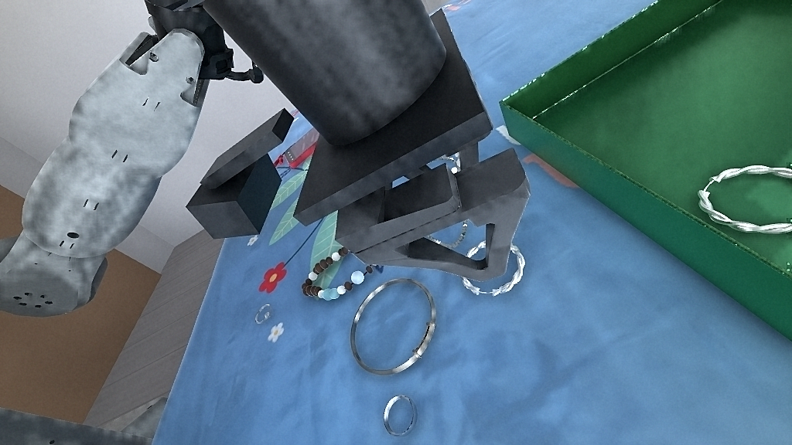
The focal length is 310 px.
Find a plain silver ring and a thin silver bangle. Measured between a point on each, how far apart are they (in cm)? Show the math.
Plain silver ring: pixel (397, 397), depth ≈ 18.1 cm
Thin silver bangle: pixel (423, 344), depth ≈ 19.2 cm
Offset across the image ≈ 3.1 cm
Depth offset = 19.2 - 18.1 = 1.1 cm
Straight-line distance = sqrt(offset across the image^2 + depth offset^2) = sqrt(3.1^2 + 1.1^2) = 3.3 cm
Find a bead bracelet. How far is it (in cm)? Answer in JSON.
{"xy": [309, 290], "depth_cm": 27.8}
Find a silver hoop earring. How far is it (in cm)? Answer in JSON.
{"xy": [517, 279], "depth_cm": 18.9}
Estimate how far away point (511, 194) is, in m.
0.095
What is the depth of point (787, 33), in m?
0.203
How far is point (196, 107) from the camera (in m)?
0.312
